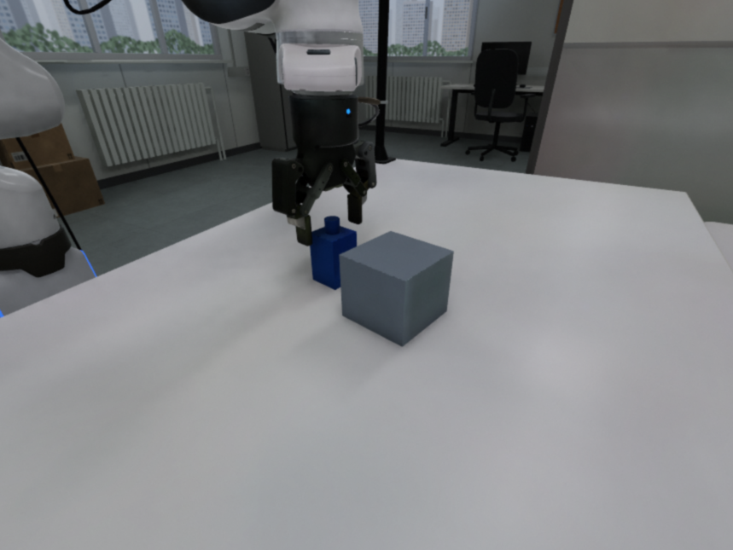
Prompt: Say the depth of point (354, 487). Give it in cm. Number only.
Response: 27.1

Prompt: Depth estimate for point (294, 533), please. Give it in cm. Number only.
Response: 24.5

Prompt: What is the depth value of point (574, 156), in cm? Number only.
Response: 150.9

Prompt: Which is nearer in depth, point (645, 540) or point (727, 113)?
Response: point (645, 540)

